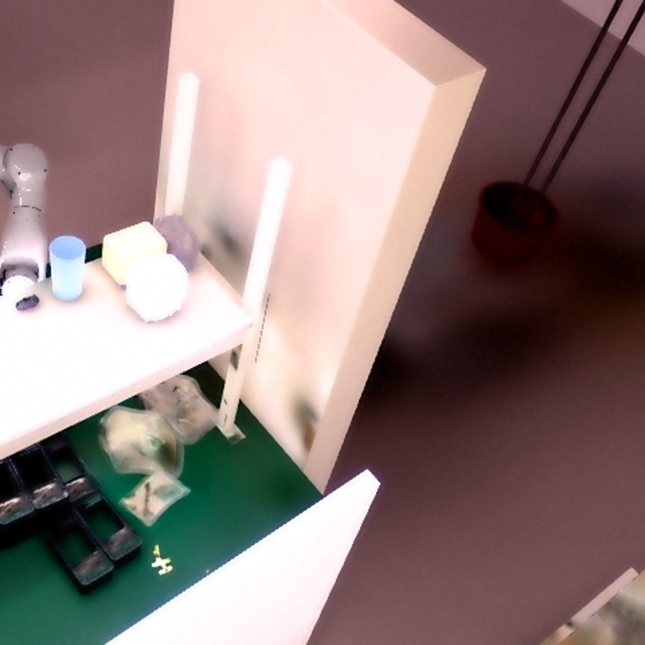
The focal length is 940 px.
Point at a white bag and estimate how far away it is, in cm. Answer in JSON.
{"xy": [149, 293], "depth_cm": 187.7}
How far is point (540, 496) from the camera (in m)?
3.261
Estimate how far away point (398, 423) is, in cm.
337.5
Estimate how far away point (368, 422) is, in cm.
335.8
